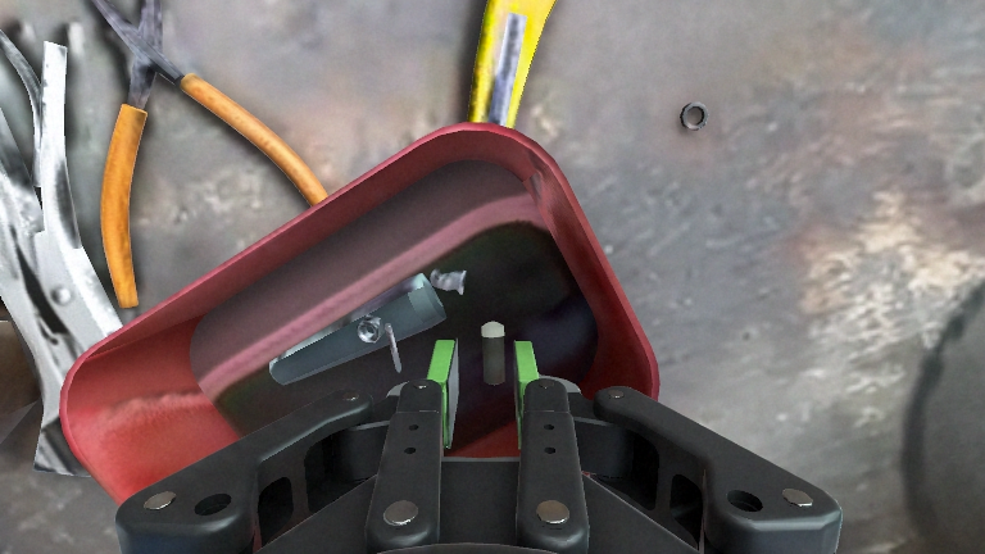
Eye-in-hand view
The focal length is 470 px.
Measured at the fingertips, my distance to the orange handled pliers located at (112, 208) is 18 centimeters.
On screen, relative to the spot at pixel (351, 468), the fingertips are higher.
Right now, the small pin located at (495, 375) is 3 centimeters from the gripper tips.
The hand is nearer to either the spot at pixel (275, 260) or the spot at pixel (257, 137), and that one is the spot at pixel (275, 260).
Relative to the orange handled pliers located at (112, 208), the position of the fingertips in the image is lower.
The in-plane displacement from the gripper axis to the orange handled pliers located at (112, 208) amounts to 17 centimeters left and 6 centimeters up.
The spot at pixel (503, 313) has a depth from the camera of 20 centimeters.
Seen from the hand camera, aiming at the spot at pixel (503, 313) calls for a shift up.
